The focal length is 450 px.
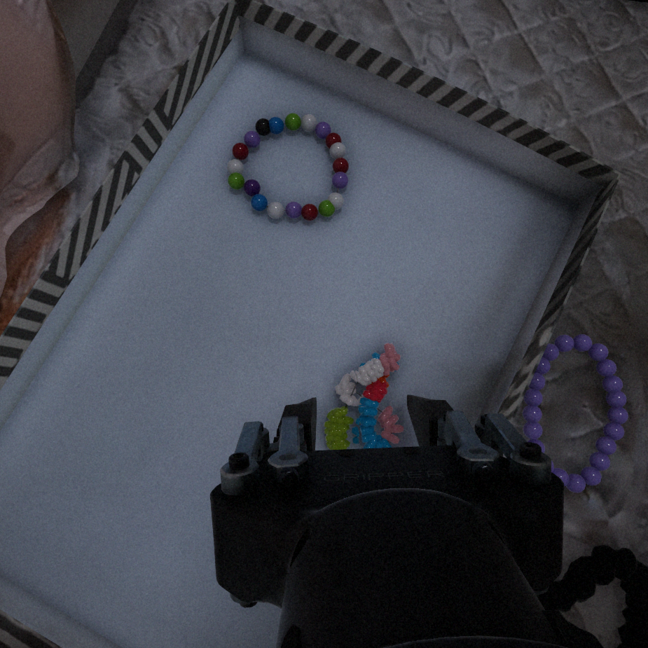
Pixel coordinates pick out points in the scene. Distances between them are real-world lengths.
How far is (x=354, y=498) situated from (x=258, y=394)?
0.161 meters

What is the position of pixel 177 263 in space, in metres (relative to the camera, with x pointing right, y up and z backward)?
(-0.084, 0.035, -0.261)

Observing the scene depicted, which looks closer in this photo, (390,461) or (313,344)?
(390,461)

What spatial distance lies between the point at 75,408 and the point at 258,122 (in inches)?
7.56

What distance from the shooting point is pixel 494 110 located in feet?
0.773

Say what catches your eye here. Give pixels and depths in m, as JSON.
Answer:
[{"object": "purple beaded bracelet", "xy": [532, 417], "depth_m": 0.236}, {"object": "multicolour round bead bracelet", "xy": [338, 147], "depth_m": 0.260}, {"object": "black scrunchie", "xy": [636, 643], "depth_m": 0.213}, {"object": "multicolour twisted bracelet", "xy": [381, 368], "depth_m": 0.231}]

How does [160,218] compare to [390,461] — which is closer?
[390,461]

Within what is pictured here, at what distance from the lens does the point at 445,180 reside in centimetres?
26.5

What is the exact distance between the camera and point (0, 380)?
0.230 m

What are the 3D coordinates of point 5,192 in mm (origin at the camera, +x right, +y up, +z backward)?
(-169, 70, -242)

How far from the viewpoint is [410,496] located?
0.288ft

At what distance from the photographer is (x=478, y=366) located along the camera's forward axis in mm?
247

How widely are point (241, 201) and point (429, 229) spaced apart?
0.112 metres

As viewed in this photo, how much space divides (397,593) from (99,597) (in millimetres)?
234

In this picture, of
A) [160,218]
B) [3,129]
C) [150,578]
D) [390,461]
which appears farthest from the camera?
[160,218]

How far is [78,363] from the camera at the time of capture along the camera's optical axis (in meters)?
0.252

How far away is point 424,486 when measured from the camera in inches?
4.58

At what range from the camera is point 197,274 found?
0.259 metres
